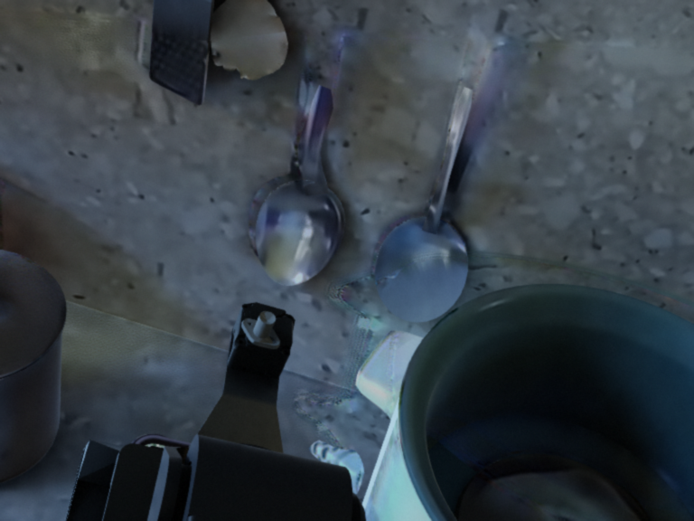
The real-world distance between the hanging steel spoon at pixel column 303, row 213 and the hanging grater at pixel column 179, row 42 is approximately 6.0 inches.
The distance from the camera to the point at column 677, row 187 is 26.7 inches.
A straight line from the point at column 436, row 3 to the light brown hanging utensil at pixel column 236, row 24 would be 4.9 inches long.
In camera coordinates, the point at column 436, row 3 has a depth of 25.0 inches.
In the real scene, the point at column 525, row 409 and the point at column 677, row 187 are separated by 7.6 inches, point to point.
